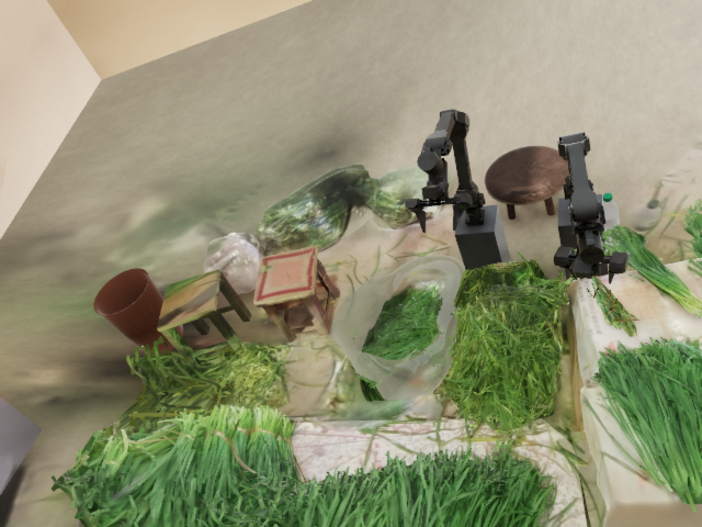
Q: distance between the spot at (495, 269) and the square stool at pixel (313, 307), in meters?
0.69 metres
distance from camera to the green chives at pixel (414, 357), in meters?
2.02 metres
Tell me how far it is between the green chives at pixel (414, 357) and the spot at (548, 190). Give it in meters.
0.85 metres
Let me check the distance from the spot at (306, 307) to the spot at (686, 356). Give it in meters.
1.29 metres
Give me the depth of the spot at (495, 269). Give it in meters.
2.12 metres
How far are the spot at (472, 209) and the spot at (633, 451) from each other, in meters?
0.96 metres
